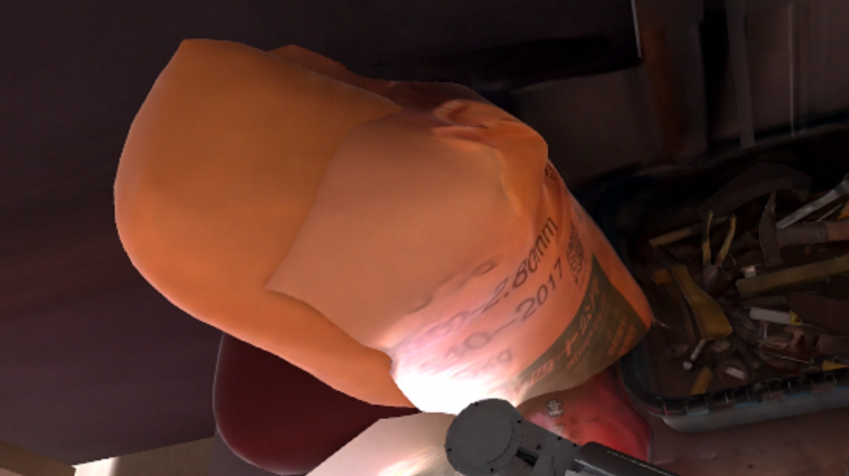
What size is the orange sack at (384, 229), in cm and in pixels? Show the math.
Physical span ≈ 62.6 cm
Edge pixels: (141, 105), (626, 353)
Span in the image = √((626 − 141)² + (353 − 105)²) = 545 px
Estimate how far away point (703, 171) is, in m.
1.128
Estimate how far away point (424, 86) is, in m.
0.931
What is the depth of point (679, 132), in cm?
112.6
